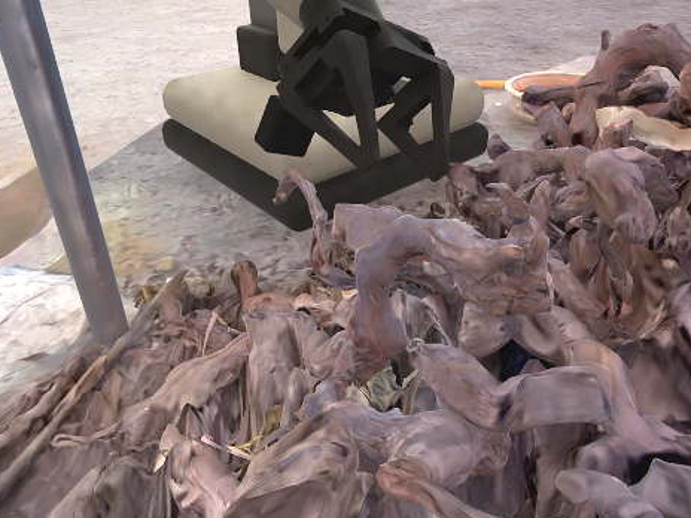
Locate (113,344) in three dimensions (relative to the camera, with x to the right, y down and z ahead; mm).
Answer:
(-294, 109, 716)

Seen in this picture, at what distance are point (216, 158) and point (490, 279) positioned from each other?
78.1cm

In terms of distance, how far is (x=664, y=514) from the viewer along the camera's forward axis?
0.30 meters

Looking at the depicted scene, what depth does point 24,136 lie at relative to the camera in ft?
5.16

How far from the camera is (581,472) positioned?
326 millimetres

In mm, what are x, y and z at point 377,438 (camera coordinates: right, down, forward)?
(22, 122, 383)

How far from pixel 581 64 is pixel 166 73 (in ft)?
4.81

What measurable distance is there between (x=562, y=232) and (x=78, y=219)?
58.4cm

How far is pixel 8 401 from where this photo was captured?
26.05 inches

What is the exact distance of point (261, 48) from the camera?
3.463ft

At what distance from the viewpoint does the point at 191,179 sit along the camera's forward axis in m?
1.19

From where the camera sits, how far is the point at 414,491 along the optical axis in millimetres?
317

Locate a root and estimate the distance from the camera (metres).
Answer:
(615,188), 0.440 metres

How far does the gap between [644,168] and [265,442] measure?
383mm

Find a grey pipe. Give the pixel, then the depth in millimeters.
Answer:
(42, 79), 527 millimeters

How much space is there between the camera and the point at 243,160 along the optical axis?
979 mm

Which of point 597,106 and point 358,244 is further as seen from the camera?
point 597,106

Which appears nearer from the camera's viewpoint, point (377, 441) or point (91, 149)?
point (377, 441)

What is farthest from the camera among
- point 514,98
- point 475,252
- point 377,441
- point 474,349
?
point 514,98
